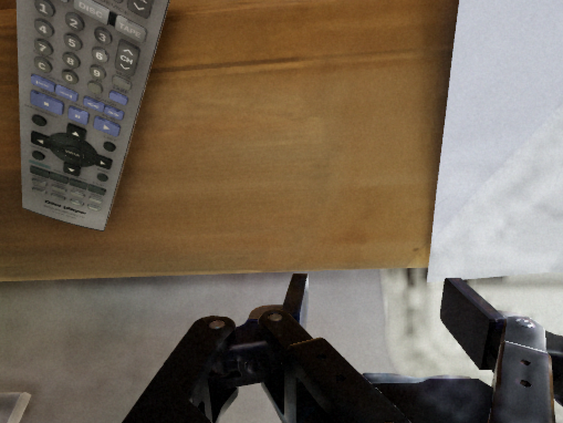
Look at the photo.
The along-axis distance from the fingertips to the point at (42, 119) works out to 3 centimeters.
To face the point at (44, 86) head-on, the hand should translate 15 centimeters left and 9 centimeters up.
In the wrist view, the vertical jog that puts the tool tip in line with the point at (42, 119) is 8 centimeters up.
In the camera picture, the jaws need to travel toward the point at (76, 150) by going up.
The camera depth at the point at (76, 150) is 19 centimeters.
The horizontal offset in the image from the tool tip to the point at (76, 150) is 16 centimeters left.
The approach depth from the fingertips to the point at (44, 86) is about 2 centimeters.
With respect to the gripper tips, the lateral displacement of the point at (42, 119) is 16 centimeters left.
